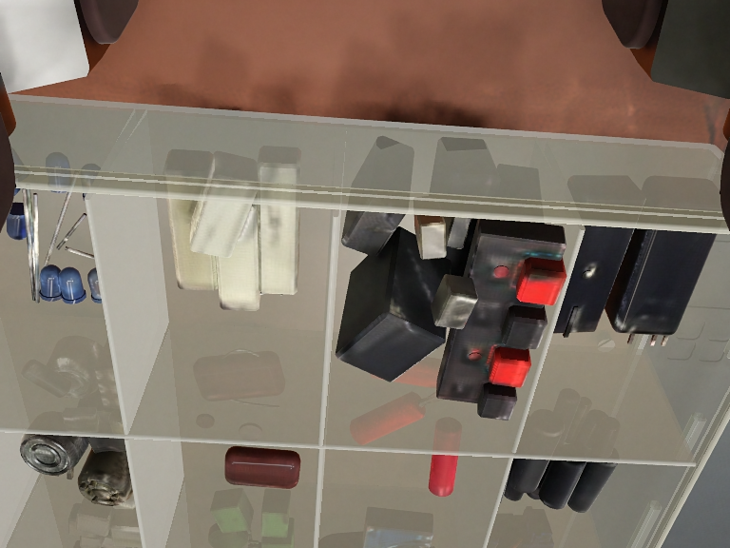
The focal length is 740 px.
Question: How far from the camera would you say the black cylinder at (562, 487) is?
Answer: roughly 22.1 centimeters

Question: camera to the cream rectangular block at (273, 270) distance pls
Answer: roughly 17.8 centimeters

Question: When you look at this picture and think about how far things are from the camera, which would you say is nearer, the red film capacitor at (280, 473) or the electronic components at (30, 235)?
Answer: the electronic components

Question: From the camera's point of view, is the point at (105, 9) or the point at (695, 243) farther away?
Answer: the point at (695, 243)

